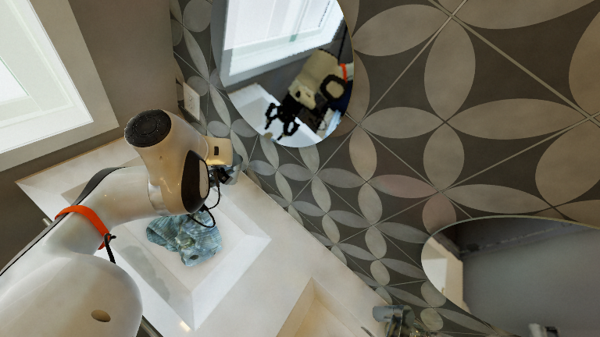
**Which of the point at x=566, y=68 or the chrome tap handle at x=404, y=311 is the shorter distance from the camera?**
The point at x=566, y=68.

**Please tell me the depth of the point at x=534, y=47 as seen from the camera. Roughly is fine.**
Approx. 11 inches.

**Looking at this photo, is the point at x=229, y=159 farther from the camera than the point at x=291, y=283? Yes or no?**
No.

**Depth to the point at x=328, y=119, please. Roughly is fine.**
Approx. 19 inches.

